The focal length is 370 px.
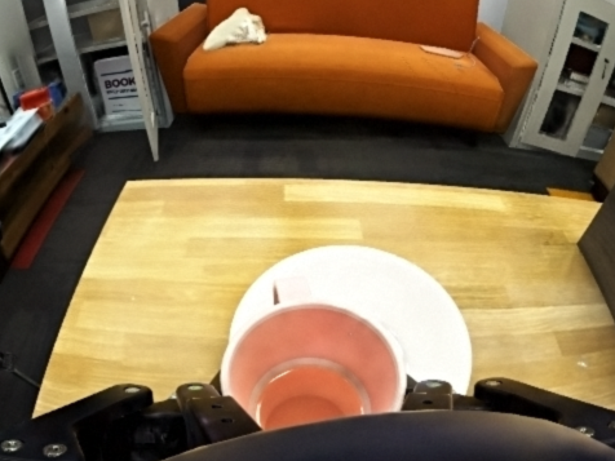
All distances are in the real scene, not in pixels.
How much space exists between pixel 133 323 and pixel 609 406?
42.4 centimetres

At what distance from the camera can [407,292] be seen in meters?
0.270

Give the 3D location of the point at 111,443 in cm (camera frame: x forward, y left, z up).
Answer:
(8.1, 5.5, -5.9)

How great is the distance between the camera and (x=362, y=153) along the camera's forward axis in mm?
1764

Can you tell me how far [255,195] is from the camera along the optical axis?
39.4cm

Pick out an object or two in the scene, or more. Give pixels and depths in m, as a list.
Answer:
- white crumpled cloth (248,29): 1.707 m

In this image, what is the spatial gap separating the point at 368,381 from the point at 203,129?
194.0 cm

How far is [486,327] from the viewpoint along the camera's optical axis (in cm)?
28.7

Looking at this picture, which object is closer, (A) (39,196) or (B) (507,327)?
(B) (507,327)

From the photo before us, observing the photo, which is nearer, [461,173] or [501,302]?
[501,302]

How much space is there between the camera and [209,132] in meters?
1.871

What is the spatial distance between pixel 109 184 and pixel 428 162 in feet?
5.024

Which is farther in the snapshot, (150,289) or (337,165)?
(337,165)

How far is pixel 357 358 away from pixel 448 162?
1.802m

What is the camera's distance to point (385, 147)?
181.1 cm

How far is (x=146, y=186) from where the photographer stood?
0.403 metres

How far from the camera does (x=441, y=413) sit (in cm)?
2.3

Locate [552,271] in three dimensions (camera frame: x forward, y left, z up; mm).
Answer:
(334, -260, -39)
